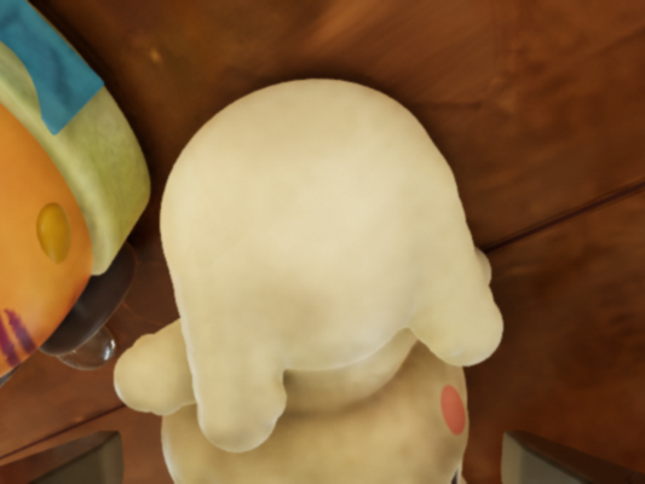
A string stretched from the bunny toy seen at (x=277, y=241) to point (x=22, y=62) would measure 6 cm.
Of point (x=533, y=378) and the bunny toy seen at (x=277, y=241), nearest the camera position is the bunny toy seen at (x=277, y=241).
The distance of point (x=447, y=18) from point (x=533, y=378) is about 8 cm.
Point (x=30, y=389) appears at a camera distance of 25 cm.
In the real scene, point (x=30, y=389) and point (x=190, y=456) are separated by 12 cm, point to point.
